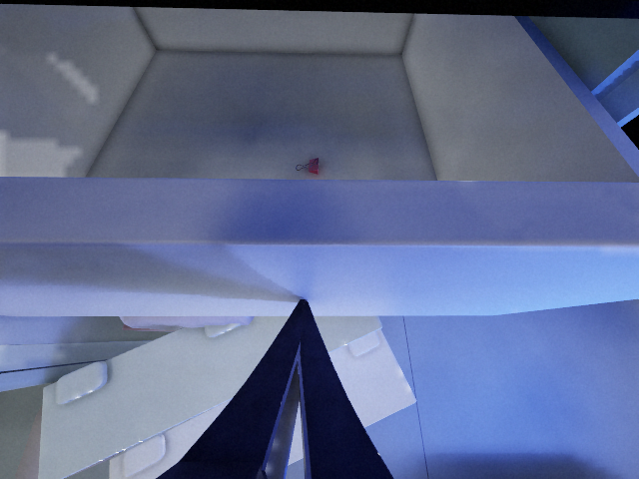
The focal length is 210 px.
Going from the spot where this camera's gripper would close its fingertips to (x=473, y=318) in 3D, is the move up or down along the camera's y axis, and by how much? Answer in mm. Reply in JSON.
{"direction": "down", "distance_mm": 193}

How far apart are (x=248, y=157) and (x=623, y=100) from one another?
0.252 meters

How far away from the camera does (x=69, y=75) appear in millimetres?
196

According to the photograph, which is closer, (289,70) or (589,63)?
(589,63)

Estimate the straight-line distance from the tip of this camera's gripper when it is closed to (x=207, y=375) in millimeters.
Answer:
167

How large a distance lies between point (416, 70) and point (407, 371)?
0.627 metres

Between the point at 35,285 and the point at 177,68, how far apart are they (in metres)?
0.341

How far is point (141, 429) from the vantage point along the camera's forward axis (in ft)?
0.589

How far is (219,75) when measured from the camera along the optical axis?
0.281 m

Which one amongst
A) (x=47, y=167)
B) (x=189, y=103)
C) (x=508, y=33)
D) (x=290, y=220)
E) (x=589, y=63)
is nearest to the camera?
(x=290, y=220)

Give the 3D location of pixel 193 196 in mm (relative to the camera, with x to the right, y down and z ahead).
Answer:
(-24, -8, 42)

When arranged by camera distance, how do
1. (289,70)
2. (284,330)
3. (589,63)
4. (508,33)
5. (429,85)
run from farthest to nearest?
1. (289,70)
2. (429,85)
3. (508,33)
4. (589,63)
5. (284,330)

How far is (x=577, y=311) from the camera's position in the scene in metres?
0.620

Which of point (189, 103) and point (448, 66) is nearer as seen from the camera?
point (448, 66)

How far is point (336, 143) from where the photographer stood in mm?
235

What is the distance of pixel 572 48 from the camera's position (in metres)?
0.114

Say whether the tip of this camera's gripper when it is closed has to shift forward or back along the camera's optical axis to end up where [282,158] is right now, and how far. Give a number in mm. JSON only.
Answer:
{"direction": "forward", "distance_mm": 129}

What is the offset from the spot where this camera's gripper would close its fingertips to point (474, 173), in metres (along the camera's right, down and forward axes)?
(0.127, -0.083, 0.070)

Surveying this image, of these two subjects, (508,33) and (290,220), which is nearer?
(290,220)

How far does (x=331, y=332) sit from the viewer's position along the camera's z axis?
212 millimetres

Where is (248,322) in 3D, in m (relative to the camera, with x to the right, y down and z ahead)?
(-0.070, 0.082, 0.211)

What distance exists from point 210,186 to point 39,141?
10.04 inches

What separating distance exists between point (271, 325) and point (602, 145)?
244 millimetres

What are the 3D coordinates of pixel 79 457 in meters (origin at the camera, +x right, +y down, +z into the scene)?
(-0.192, 0.175, 0.172)

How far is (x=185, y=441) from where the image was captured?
0.234 m

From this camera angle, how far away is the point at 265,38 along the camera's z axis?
11.43 inches

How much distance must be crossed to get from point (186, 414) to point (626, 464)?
3.060 ft
